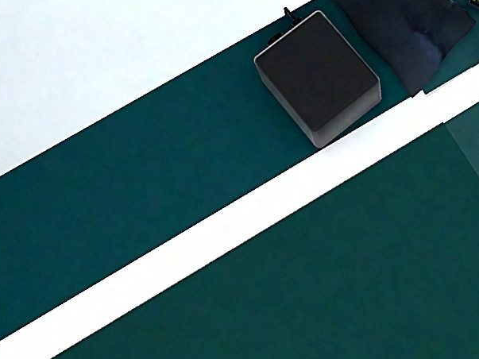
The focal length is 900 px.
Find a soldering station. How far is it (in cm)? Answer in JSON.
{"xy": [333, 90], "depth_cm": 117.9}
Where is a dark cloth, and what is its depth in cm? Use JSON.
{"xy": [394, 1], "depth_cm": 130.2}
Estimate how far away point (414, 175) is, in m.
1.233
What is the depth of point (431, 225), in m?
1.210
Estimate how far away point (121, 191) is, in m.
1.237
